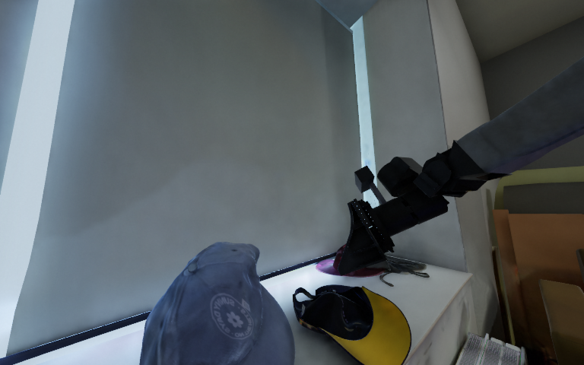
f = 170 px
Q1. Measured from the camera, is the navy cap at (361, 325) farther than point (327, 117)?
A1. No.

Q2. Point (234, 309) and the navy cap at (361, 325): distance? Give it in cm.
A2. 33.3 centimetres.

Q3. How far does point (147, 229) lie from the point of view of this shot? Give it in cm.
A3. 41.5 centimetres.

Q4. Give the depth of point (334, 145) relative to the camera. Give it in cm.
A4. 96.0 centimetres.

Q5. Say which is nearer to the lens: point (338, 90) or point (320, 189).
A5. Point (320, 189).

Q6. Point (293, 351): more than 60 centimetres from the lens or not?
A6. No.

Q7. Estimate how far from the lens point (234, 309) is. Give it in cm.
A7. 24.5 centimetres.

